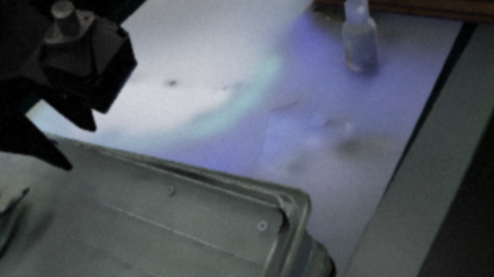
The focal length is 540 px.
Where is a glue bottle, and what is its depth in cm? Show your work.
Location: (365, 44)
Endpoints: (344, 47), (377, 43)
Apparent size = √((377 − 344)² + (47 − 43)²) = 33 px
Physical size ≈ 2.9 cm
Distance = focal length × physical size / apparent size = 540 × 2.9 / 33 = 47.5 cm
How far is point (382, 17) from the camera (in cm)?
55.3
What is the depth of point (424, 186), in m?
0.389
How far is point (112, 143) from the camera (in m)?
0.529
